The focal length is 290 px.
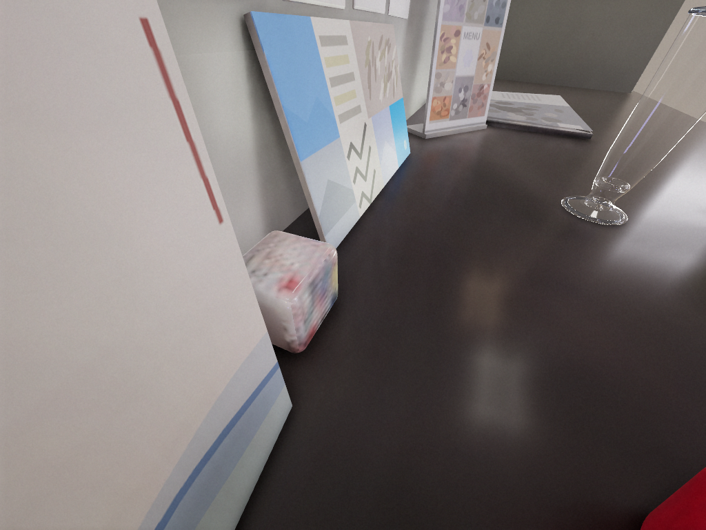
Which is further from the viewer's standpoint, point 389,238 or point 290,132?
point 389,238

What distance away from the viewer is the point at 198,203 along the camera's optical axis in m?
0.060

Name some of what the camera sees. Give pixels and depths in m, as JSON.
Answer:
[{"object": "menu stand", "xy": [449, 98], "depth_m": 0.436}, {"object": "blue patterned panel", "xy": [359, 105], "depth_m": 0.244}, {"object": "clear tall glass", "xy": [678, 78], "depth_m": 0.200}, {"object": "grey magazine", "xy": [555, 119], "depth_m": 0.531}]

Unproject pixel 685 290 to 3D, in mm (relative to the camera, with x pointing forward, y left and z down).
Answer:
(201, -232, 18)

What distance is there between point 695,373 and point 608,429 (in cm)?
7.2

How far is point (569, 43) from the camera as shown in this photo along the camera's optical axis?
3.189ft

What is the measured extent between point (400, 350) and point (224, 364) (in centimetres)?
9.7

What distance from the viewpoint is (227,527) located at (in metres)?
0.090

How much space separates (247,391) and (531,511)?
0.109m

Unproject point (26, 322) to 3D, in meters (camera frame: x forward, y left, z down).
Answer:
(0.036, 0.041, 0.007)

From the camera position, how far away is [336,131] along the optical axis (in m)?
0.211

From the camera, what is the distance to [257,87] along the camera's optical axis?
0.162m

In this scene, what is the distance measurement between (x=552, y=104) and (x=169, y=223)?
797mm

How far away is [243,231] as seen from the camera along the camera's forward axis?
0.186 m

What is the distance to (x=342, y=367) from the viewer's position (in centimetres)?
14.2

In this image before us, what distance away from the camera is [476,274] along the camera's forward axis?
0.203 m

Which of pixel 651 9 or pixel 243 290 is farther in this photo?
pixel 651 9

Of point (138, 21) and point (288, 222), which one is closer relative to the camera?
point (138, 21)
